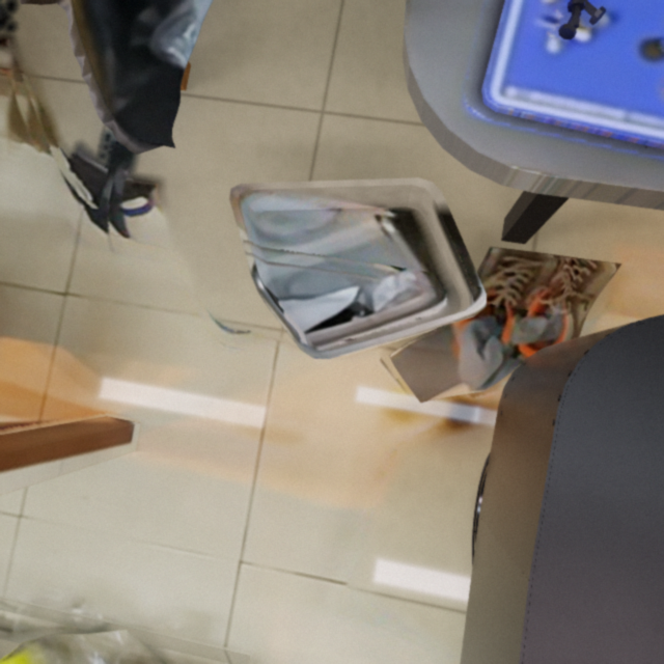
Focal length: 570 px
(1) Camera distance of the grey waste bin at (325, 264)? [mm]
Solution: 733 mm, roughly.
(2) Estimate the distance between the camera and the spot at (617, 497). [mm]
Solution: It's 532 mm away.
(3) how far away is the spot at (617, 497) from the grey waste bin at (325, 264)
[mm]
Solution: Approximately 416 mm.
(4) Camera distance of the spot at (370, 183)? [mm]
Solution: 682 mm or so.
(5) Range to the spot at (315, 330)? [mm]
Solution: 738 mm or so.
